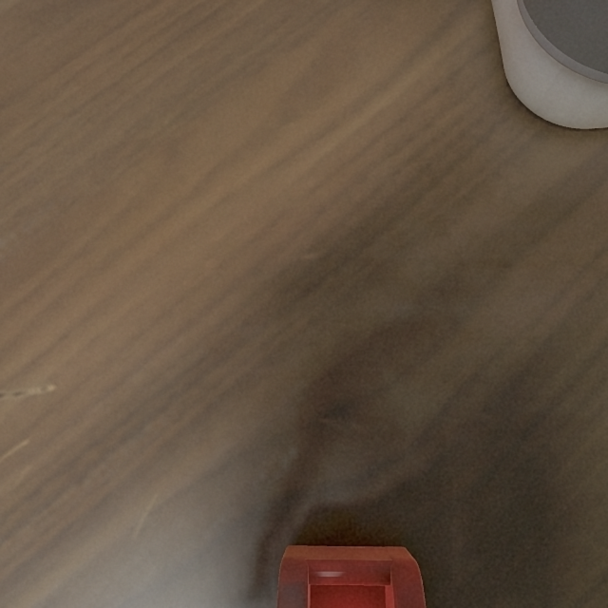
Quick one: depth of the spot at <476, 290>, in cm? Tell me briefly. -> Measured from the camera, the spot at <476, 290> is 19.0 cm away.
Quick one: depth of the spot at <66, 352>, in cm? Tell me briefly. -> Measured from the camera, the spot at <66, 352> is 19.0 cm away.
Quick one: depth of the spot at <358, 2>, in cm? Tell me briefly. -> Measured from the camera, the spot at <358, 2> is 21.6 cm away.
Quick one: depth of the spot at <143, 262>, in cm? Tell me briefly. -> Measured from the camera, the spot at <143, 262> is 19.6 cm away.
